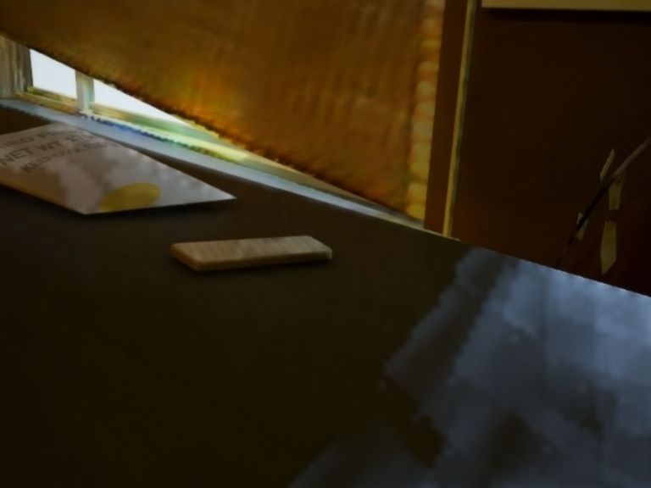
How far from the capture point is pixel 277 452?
0.736 feet

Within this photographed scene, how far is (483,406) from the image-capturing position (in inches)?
10.15

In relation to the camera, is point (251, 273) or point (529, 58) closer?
point (251, 273)

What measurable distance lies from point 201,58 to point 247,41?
0.185 metres

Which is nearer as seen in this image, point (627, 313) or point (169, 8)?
point (627, 313)

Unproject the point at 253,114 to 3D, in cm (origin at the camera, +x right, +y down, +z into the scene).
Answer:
(-16.1, -29.1, 149.4)

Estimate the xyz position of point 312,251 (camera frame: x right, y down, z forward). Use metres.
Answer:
(-0.008, 0.004, 0.398)

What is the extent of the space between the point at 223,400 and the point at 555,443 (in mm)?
123

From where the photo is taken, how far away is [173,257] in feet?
1.307

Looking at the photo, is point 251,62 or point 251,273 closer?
point 251,273

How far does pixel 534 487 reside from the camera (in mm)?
213

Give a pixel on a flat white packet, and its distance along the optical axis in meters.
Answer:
[58,159], 0.517 meters

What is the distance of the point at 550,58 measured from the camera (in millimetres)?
964

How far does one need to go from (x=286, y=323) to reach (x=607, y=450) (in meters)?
0.150

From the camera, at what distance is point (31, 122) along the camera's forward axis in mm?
839

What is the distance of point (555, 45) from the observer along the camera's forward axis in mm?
954

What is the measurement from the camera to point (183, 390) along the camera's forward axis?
25.9 centimetres

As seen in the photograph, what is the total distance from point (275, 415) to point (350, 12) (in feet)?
3.636
